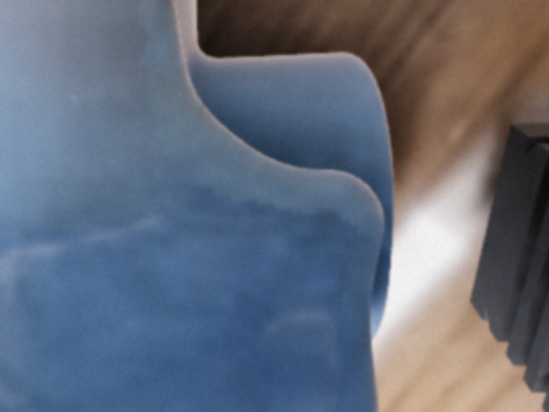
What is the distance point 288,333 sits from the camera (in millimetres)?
49

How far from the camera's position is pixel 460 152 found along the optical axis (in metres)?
0.093

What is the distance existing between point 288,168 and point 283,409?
0.019 m

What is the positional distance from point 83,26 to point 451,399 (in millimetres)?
85

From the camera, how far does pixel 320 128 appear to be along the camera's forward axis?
0.208 ft

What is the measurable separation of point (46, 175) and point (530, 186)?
49 millimetres

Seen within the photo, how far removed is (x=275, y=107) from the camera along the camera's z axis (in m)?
0.065

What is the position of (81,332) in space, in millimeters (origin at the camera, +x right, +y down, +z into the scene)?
(-15, 10, 44)

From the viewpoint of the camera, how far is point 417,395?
4.02 inches

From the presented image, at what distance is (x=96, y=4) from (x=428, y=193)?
0.210 ft

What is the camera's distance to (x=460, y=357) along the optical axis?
10.0cm

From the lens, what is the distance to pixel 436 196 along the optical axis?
9.5 cm

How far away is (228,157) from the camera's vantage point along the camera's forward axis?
43 millimetres

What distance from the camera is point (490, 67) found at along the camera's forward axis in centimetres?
9.0

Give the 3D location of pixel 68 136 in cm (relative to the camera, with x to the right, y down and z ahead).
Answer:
(-1.5, -0.5, 4.3)

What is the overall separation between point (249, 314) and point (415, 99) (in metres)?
0.055

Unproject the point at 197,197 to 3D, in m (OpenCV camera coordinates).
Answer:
(-0.006, -0.001, 0.042)
